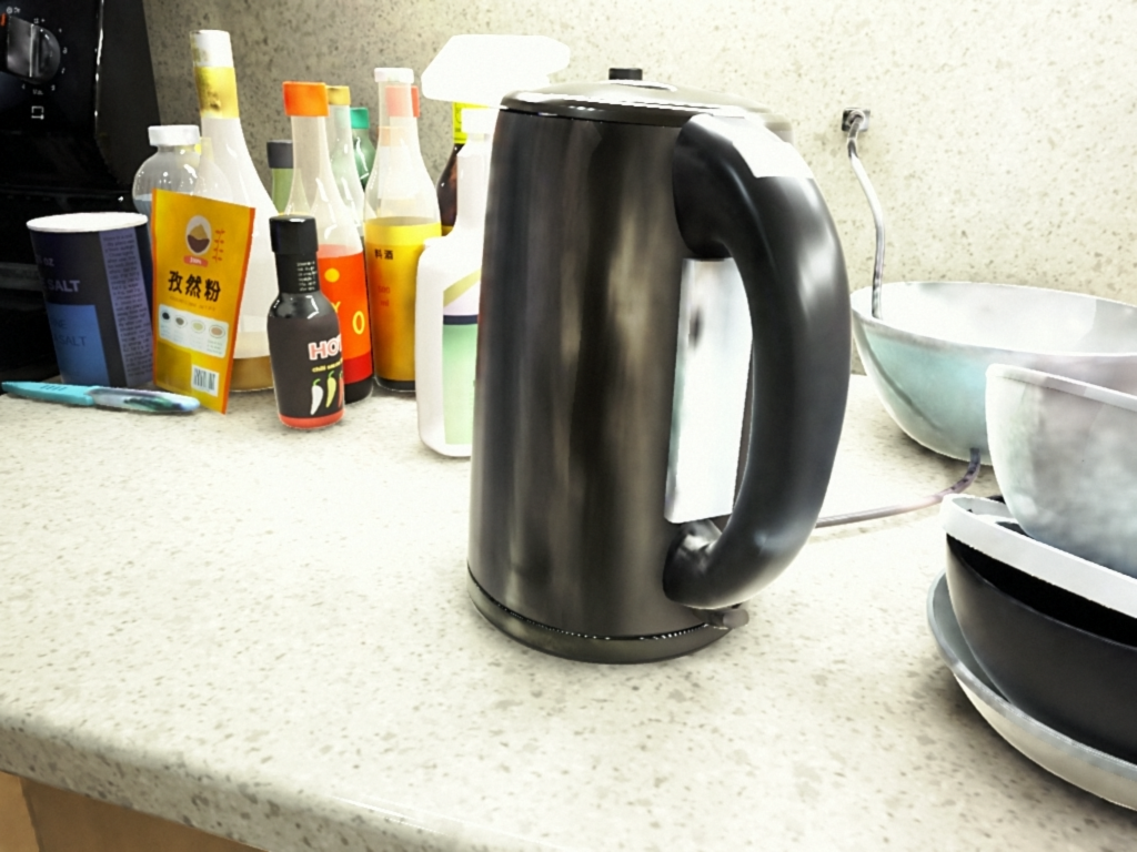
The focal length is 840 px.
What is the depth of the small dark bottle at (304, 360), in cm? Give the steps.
Physical size ≈ 12.9 cm
Edge pixels: (297, 254), (310, 428)
Size in pixels = √((310 - 297)² + (428 - 254)²) = 174 px
Distance = focal length · physical size / size in pixels = 840 · 12.9 / 174 = 62.3 cm
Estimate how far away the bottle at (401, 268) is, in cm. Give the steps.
Physical size ≈ 25.7 cm
Edge pixels: (401, 68), (401, 391)
Size in pixels = 391 - 68 = 323 px
Distance = focal length · physical size / size in pixels = 840 · 25.7 / 323 = 66.8 cm
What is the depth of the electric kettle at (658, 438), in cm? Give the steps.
Physical size ≈ 22.7 cm
Edge pixels: (648, 635), (678, 83)
Size in pixels = √((678 - 648)² + (635 - 83)²) = 553 px
Distance = focal length · physical size / size in pixels = 840 · 22.7 / 553 = 34.5 cm
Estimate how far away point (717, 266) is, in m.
0.314
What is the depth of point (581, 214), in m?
0.315
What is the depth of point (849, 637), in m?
0.400
